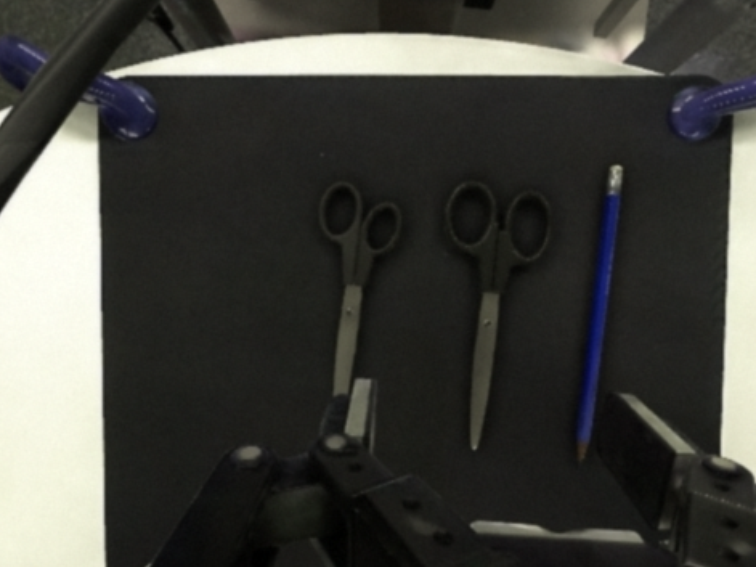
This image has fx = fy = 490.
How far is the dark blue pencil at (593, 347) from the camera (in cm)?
28.2
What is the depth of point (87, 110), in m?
0.293
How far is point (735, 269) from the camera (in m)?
0.291
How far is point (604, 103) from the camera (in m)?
0.286
